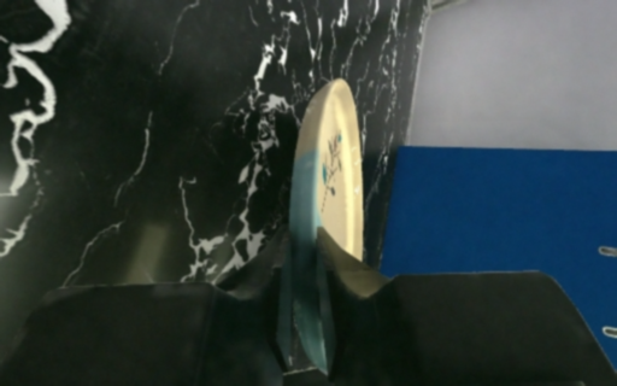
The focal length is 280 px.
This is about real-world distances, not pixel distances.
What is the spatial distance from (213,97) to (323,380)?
30.3 centimetres

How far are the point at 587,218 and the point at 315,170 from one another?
14.06 inches

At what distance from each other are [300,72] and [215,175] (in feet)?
0.417

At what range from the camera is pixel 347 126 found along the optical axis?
0.268 m

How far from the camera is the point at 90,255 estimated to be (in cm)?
13.7

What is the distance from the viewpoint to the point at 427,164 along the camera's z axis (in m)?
0.395

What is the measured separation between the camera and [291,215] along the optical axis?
0.431 feet

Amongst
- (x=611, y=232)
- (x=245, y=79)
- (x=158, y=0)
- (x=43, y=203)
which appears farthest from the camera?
(x=611, y=232)

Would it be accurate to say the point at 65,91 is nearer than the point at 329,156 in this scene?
Yes

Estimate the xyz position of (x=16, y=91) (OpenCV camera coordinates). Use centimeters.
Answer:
(-12.1, -4.2, 11.6)

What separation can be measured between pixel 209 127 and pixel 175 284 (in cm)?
16.6

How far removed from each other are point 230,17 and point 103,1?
78mm

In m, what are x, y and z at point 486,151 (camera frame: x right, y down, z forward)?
(0.235, -0.055, 0.372)

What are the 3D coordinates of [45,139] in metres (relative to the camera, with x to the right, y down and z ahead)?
(-0.115, -0.023, 0.123)

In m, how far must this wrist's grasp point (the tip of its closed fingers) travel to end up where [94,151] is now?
0.107

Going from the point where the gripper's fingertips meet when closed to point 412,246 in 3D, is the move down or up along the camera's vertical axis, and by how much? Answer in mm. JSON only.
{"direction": "down", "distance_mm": 55}

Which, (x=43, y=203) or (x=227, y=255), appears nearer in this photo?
(x=43, y=203)

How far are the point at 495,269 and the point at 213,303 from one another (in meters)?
0.378

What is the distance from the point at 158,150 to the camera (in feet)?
0.525

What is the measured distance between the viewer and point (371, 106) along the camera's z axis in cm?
35.6

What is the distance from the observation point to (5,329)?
0.379ft

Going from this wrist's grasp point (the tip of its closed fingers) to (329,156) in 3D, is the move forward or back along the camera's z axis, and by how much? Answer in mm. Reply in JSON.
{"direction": "forward", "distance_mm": 49}

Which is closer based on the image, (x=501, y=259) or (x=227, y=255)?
(x=227, y=255)

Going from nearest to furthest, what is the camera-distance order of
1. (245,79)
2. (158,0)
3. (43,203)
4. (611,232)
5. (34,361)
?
(34,361)
(43,203)
(158,0)
(245,79)
(611,232)

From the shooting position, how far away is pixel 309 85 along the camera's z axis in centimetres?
26.1

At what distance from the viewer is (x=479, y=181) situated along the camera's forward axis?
1.192ft

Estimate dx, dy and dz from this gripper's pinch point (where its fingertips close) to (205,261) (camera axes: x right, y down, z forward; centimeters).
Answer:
(-6.4, 2.9, 4.1)
